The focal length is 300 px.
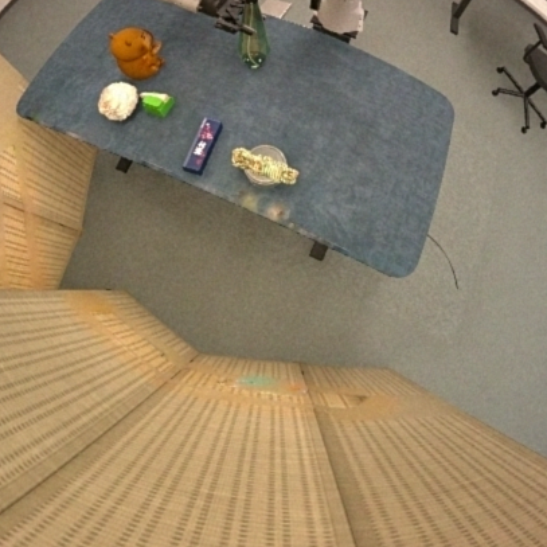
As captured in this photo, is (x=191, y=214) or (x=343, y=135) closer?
(x=343, y=135)

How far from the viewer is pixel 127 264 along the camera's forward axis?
144.5 cm

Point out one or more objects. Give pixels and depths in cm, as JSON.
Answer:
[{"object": "white ruffled ball", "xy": [122, 98], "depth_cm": 65.9}, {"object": "brown capybara toy", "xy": [141, 65], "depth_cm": 66.8}, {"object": "green spray bottle", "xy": [251, 55], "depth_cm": 68.2}, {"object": "dark blue box", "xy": [202, 143], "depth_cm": 70.8}]

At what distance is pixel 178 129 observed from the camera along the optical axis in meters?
0.74

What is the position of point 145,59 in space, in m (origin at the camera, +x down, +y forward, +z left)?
(-0.616, 0.663, 0.360)

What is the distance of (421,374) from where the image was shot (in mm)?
1478

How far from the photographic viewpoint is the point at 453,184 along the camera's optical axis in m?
1.55

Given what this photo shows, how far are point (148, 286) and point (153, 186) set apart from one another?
0.54 meters

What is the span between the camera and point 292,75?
2.525 feet

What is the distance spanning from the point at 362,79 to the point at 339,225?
0.49 meters

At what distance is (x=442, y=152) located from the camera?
2.546ft

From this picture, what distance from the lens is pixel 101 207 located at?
1455 mm

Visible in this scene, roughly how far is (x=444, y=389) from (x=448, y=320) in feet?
1.31

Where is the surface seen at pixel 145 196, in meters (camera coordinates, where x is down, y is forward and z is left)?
(-0.404, 1.470, 0.676)

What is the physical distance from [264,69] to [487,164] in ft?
5.49

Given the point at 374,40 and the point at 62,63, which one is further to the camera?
the point at 374,40

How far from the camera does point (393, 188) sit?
2.492 feet

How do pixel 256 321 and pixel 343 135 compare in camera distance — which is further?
pixel 256 321
